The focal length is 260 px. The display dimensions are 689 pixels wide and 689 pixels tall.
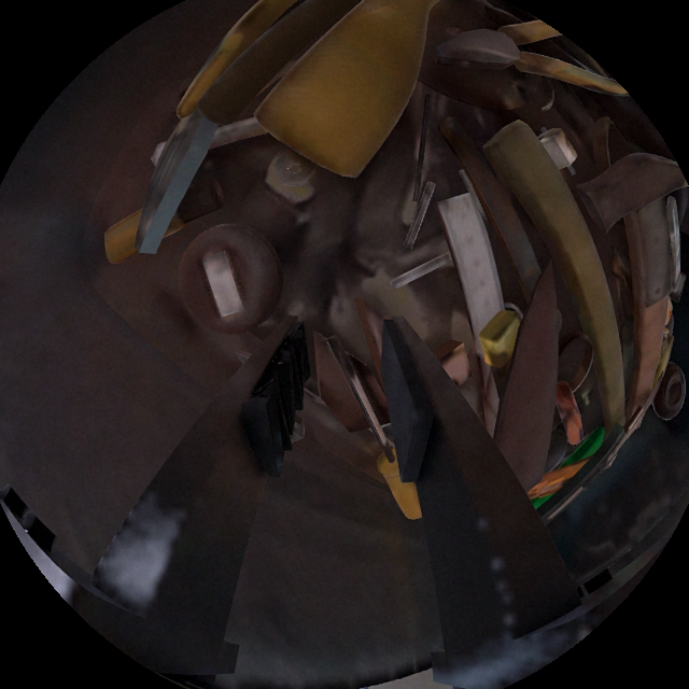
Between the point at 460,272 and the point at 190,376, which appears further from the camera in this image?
the point at 190,376

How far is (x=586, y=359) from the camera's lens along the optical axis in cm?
12.8

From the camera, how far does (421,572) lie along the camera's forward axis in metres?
0.126

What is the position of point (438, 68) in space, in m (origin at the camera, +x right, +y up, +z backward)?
(0.042, 0.122, -0.063)

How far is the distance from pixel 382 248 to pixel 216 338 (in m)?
0.089

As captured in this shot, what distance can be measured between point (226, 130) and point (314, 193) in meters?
0.046

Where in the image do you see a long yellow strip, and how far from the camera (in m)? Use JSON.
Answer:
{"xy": [538, 198], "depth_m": 0.078}

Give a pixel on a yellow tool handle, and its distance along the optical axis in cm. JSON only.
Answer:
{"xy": [353, 78], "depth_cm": 5.1}

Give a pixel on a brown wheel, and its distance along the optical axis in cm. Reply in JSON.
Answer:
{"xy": [218, 298], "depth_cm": 9.5}

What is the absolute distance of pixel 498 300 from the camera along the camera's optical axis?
0.350 feet

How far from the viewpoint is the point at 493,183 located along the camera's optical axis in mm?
86

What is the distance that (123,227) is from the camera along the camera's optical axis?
3.01 inches

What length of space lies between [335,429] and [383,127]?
13.2cm

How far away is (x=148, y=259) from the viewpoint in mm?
100

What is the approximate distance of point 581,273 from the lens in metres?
0.092

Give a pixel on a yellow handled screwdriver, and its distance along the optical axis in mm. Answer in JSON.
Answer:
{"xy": [409, 496], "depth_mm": 133}

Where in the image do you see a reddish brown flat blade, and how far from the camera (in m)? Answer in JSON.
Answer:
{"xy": [517, 403], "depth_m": 0.100}

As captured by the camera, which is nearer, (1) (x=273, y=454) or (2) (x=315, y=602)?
(1) (x=273, y=454)

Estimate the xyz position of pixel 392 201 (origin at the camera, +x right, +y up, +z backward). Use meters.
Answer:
(0.019, 0.057, -0.093)

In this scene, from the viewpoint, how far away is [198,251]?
88 millimetres

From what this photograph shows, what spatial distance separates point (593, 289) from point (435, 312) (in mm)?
99

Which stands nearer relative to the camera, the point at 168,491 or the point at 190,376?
the point at 168,491
